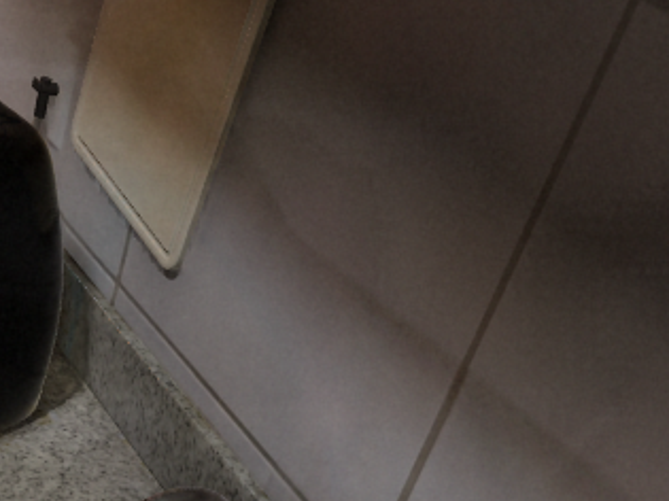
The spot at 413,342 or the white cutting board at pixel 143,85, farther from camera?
The white cutting board at pixel 143,85 is further away.
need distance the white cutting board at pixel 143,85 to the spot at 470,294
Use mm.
I get 463 mm.
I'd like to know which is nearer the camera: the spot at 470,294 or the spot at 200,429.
Looks like the spot at 470,294.
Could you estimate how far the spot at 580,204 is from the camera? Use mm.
574 mm or so.
